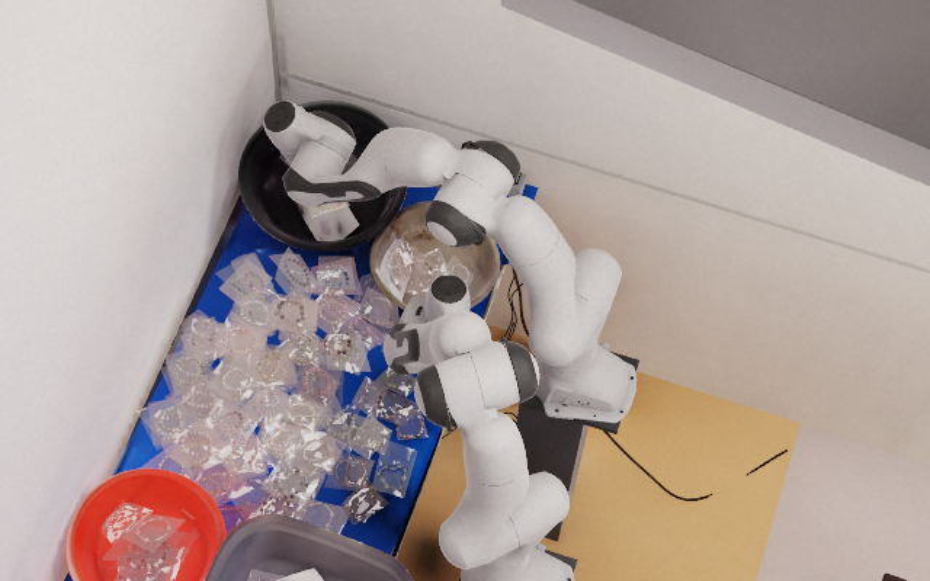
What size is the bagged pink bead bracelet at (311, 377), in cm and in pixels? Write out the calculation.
Physical span: about 8.9 cm
Opposite edges: (296, 372), (337, 388)
Span in the image = sqrt((337 - 296)^2 + (388 - 372)^2) = 44 px
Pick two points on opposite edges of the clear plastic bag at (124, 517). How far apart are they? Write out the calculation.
Physical span: about 9.3 cm
Opposite edges: (103, 535), (140, 505)
Span in the image = sqrt((140 - 103)^2 + (535 - 505)^2) = 48 px
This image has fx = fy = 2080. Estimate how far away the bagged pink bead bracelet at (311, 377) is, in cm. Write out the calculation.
Depth = focal length * physical span / span in the image = 2080 * 8.9 / 44 = 420.7 cm
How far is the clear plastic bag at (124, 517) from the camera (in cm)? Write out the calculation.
Depth = focal length * physical span / span in the image = 2080 * 9.3 / 48 = 403.0 cm
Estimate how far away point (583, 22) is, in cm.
231.7
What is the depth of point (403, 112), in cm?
445.1
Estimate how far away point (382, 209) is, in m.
4.48
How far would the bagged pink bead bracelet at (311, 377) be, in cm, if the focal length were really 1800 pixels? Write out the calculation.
Depth = focal length * physical span / span in the image = 1800 * 8.9 / 44 = 364.1 cm
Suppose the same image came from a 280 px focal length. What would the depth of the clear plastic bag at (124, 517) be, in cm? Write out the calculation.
Depth = focal length * physical span / span in the image = 280 * 9.3 / 48 = 54.2 cm
